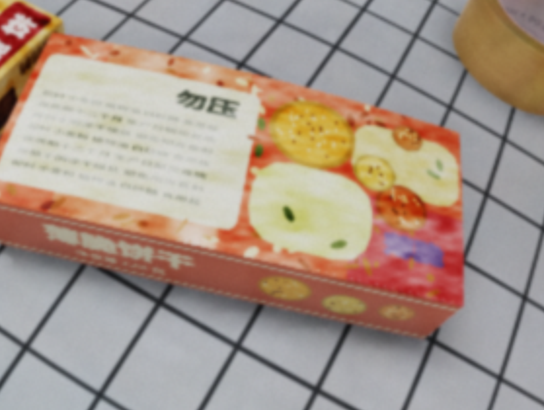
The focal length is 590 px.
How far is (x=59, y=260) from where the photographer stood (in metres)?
0.250

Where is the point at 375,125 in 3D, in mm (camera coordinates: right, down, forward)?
(47, -36, 263)

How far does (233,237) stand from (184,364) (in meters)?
0.059

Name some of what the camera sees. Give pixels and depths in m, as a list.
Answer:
- orange snack box (285, 204): 0.233 m
- yellow tape roll (509, 22): 0.321 m

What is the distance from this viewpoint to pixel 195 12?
34.6 centimetres

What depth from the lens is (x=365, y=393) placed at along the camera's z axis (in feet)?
0.792

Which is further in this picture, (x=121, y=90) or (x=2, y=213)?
(x=121, y=90)

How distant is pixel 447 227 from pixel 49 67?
0.624 feet

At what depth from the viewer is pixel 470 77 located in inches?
14.11

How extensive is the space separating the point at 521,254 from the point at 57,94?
243 mm

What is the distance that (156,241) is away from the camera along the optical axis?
0.220 metres

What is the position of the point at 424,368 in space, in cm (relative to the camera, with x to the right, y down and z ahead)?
(6.9, 7.2, 25.2)

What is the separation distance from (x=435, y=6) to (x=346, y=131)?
0.626 ft

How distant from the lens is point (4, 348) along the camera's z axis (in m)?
0.225

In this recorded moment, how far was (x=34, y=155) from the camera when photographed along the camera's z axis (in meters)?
0.227

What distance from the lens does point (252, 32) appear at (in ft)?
1.129
